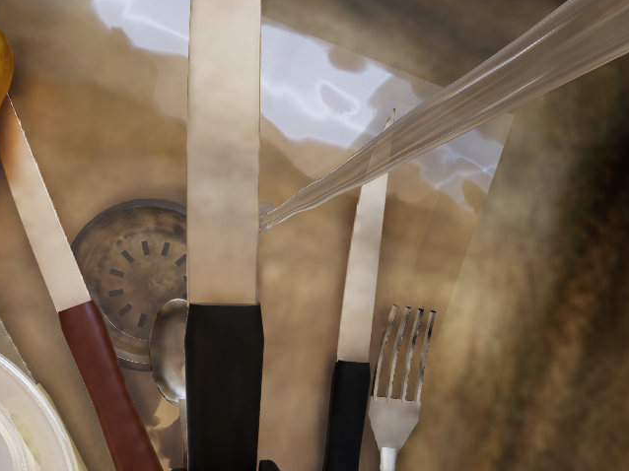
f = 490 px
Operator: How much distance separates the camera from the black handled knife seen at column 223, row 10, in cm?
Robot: Around 9.1 centimeters.
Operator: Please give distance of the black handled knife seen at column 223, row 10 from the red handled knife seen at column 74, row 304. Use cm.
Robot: Roughly 13.5 centimeters.
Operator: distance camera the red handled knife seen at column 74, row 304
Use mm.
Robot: The red handled knife seen at column 74, row 304 sits about 179 millimeters away.
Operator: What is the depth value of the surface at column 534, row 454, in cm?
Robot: It's roughly 19.0 centimeters from the lens.
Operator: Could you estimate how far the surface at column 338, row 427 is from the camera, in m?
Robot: Somewhere near 0.193 meters.
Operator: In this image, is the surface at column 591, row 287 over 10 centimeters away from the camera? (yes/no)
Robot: Yes.
